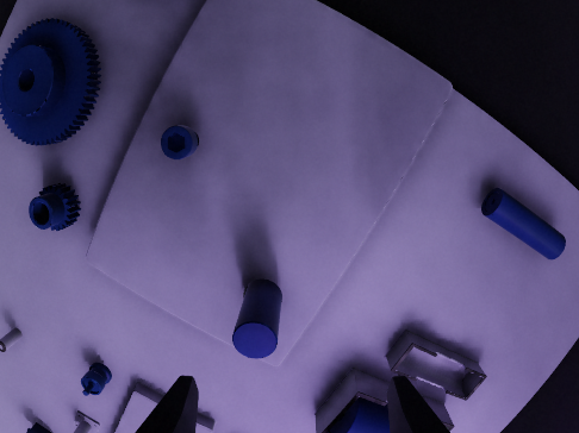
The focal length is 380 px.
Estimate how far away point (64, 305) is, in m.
0.179
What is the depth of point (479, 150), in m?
0.159
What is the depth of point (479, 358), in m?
0.181
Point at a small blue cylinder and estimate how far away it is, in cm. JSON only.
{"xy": [496, 208], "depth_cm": 15.0}
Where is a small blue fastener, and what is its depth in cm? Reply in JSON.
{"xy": [181, 137], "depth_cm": 13.7}
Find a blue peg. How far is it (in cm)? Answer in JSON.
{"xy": [257, 333], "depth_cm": 12.4}
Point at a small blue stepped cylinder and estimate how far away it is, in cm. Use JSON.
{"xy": [100, 372], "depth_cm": 18.0}
